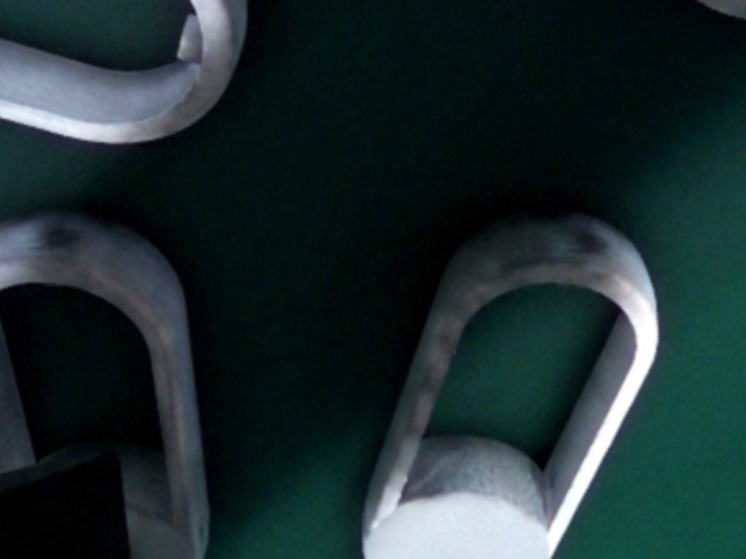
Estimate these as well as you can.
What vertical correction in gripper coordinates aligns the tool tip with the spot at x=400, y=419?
down by 79 millimeters
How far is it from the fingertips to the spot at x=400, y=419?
194 millimeters
